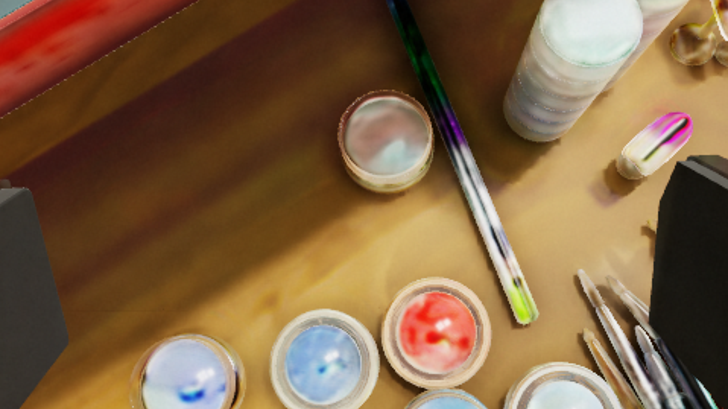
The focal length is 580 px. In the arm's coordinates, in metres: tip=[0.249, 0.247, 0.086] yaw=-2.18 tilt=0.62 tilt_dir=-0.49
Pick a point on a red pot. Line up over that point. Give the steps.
Red pot: pixel (423, 339)
Where the gripper would land: (392, 312)
Error right in the image ≈ 0.010 m
Error up in the image ≈ -0.009 m
Image right, in the arm's axes = (cos(yaw), sin(yaw)) = (cos(-2.18), sin(-2.18)) = (-0.572, -0.820)
Image up, in the arm's axes = (-sin(yaw), cos(yaw)) = (0.820, -0.572)
Move = error right × image right + error up × image up = 0.010 × (-0.572, -0.820) + (-0.009) × (0.820, -0.572) = (-0.013, -0.003) m
New position = tip + move = (0.249, 0.247) + (-0.013, -0.003) = (0.236, 0.244) m
Distance to move = √((-0.013)² + (-0.003)²) = 0.013 m
Lined up already (within 0.02 m)? 0.013 < 0.02, so yes
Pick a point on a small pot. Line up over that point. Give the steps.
Small pot: pixel (367, 136)
Where the gripper would land: (392, 312)
Error right in the image ≈ -0.006 m
Error up in the image ≈ 0.066 m
Image right, in the arm's axes = (cos(yaw), sin(yaw)) = (cos(-2.18), sin(-2.18)) = (-0.572, -0.820)
Image up, in the arm's axes = (-sin(yaw), cos(yaw)) = (0.820, -0.572)
Move = error right × image right + error up × image up = -0.006 × (-0.572, -0.820) + 0.066 × (0.820, -0.572) = (0.058, -0.033) m
New position = tip + move = (0.249, 0.247) + (0.058, -0.033) = (0.307, 0.214) m
Distance to move = √(0.058² + (-0.033)²) = 0.067 m
Lined up already (within 0.02 m)? 0.067 ≥ 0.02, so no
